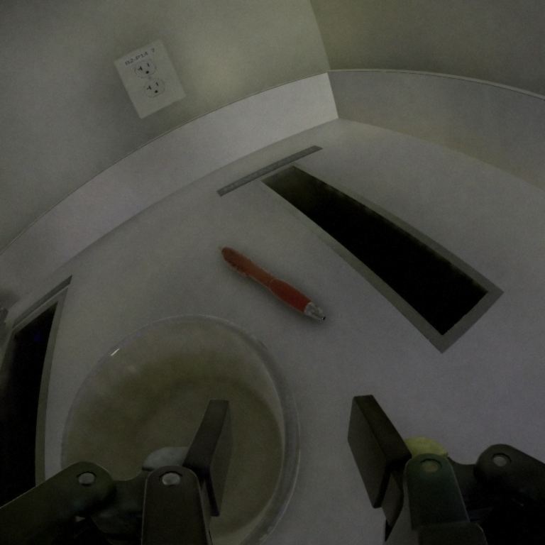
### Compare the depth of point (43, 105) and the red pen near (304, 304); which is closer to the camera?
The red pen near (304, 304) is nearer.

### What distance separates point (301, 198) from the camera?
Looks like 0.414 m.

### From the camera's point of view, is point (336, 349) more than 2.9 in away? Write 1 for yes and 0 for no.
1

